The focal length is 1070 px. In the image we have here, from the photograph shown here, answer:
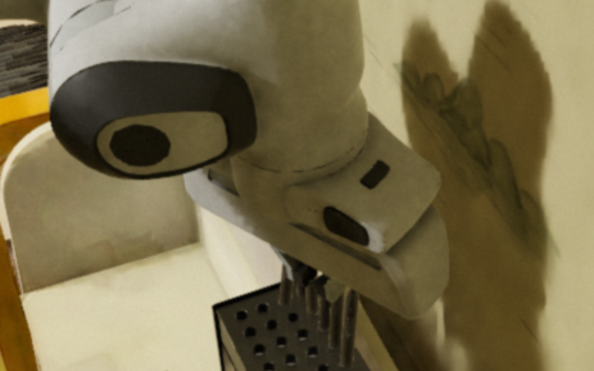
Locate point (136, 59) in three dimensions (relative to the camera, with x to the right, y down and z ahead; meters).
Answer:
(-0.083, -0.065, 0.553)

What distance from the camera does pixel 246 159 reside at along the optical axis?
2.055ft

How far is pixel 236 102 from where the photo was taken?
56.5 centimetres

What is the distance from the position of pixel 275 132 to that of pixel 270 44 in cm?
6.5

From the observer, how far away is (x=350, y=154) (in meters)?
0.629

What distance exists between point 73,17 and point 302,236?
0.212m

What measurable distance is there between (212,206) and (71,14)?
0.207 metres

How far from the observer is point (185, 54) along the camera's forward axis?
55.5cm

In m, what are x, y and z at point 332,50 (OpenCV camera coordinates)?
(0.019, -0.071, 0.565)

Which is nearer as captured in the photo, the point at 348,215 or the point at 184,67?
the point at 184,67

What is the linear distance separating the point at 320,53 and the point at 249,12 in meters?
0.046

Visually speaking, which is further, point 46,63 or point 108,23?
point 46,63

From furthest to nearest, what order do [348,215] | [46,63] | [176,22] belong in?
1. [46,63]
2. [348,215]
3. [176,22]

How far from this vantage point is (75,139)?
0.574 m

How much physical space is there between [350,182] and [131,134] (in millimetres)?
137

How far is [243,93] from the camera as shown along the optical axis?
56.6 cm

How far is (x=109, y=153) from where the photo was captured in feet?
1.885

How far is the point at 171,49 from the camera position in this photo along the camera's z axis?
21.78 inches

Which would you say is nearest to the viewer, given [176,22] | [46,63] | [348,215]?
[176,22]

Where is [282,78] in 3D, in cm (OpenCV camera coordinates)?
(-0.7, -5.6, 56.6)

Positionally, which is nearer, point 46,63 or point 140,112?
point 140,112

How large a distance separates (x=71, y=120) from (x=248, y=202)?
0.454 ft

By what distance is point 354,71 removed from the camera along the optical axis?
1.937ft
